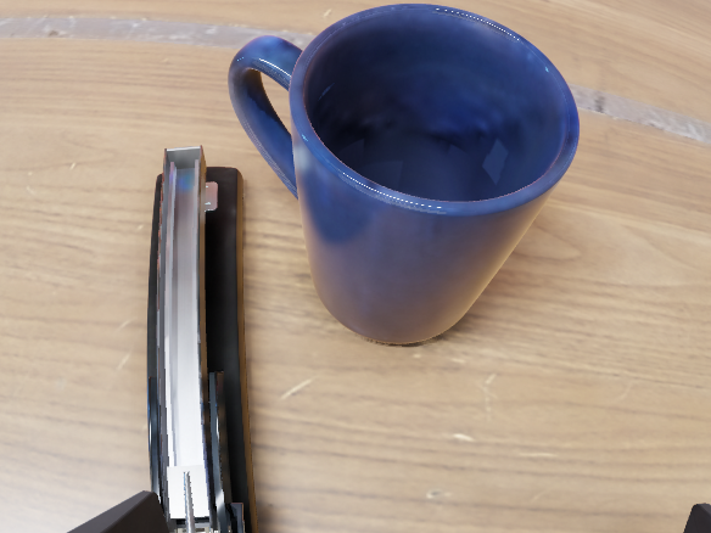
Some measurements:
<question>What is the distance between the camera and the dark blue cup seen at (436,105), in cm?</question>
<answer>21.1 cm</answer>
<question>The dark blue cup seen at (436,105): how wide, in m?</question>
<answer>0.085 m</answer>
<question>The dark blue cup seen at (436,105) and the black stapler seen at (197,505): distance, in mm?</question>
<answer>155 mm</answer>
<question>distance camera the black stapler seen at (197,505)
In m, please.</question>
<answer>0.177 m</answer>
